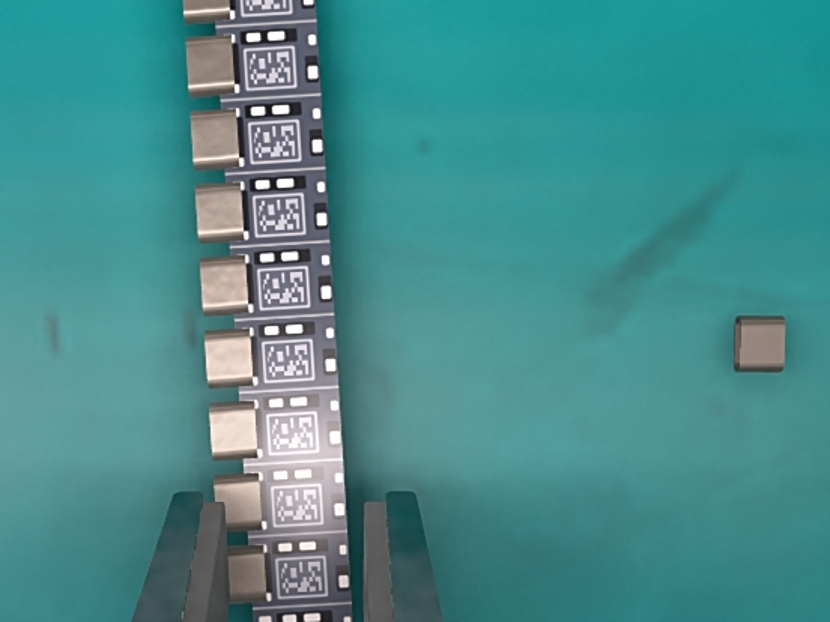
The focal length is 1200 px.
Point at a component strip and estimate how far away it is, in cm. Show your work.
Location: (280, 143)
Endpoints: (201, 297), (332, 289)
Apparent span = sqrt((332 - 201)**2 + (297 - 289)**2) = 131 px
Actual span ~ 2.0 cm
Depth = focal length * actual span / apparent span = 1200 * 2.0 / 131 = 18.3 cm
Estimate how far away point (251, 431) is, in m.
0.180
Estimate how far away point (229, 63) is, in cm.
17.8
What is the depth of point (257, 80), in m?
0.179
